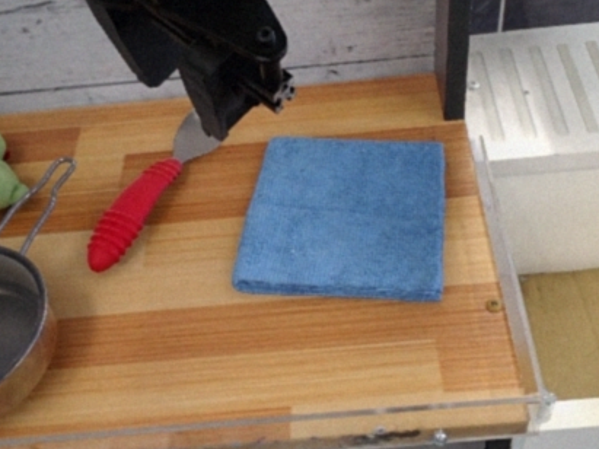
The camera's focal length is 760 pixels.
The red handled spoon at pixel (108, 248) is how far from the camera? In centimeters, please. Format: JSON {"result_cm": 38.6}
What is the Euclidean distance between the red handled spoon at pixel (108, 248) and the blue folded cloth at pixel (328, 242)? In centimeters, please. Format: JSON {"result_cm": 11.2}
Planning a pinch grasp on the blue folded cloth at pixel (328, 242): how wide is it? In centimeters, please. Format: JSON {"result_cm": 10.4}
